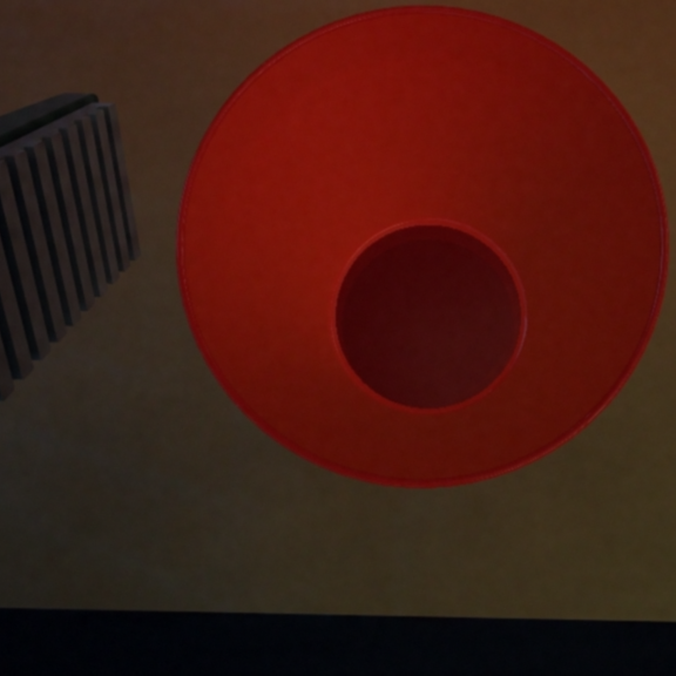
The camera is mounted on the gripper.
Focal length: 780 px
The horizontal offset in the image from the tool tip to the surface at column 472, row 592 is 0.01 m to the right.
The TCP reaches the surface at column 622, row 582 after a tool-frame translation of 0.06 m to the right, 0.14 m down and 0.05 m forward.
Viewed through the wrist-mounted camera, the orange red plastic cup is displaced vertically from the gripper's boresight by 0.05 m down.
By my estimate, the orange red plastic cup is 0.20 m from the camera.
